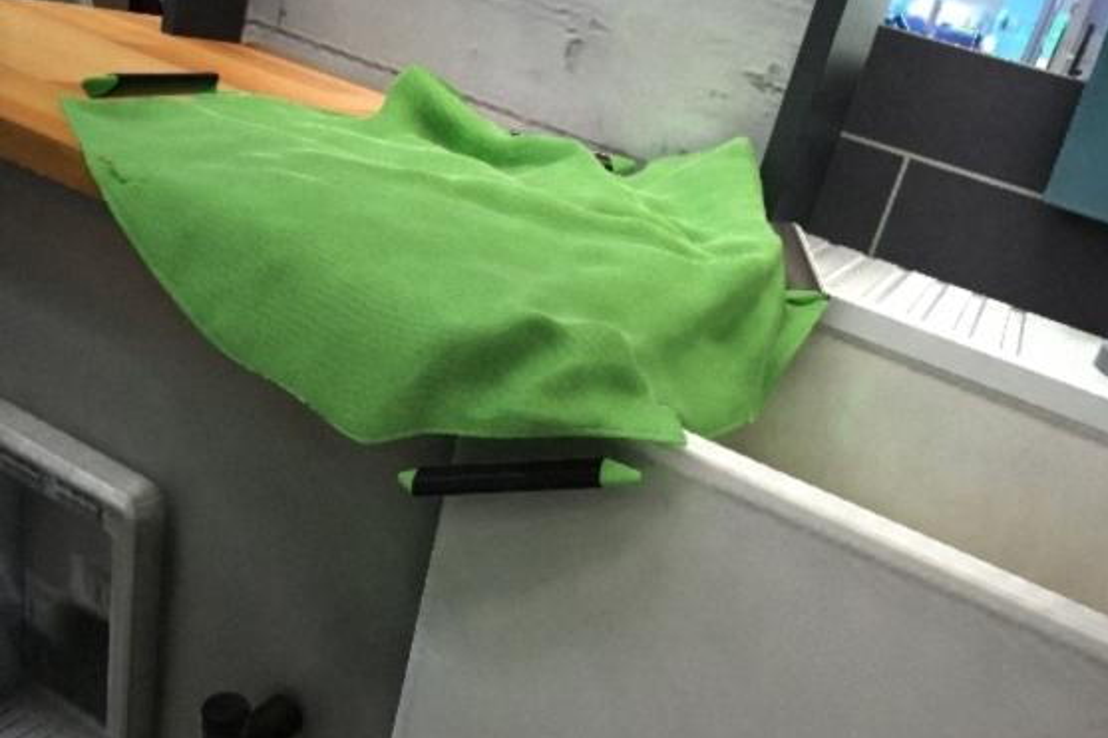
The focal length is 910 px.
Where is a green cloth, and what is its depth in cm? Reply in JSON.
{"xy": [378, 327], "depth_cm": 21.6}
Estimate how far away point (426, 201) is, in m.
0.269
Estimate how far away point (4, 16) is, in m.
0.400
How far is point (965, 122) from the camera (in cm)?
41.1
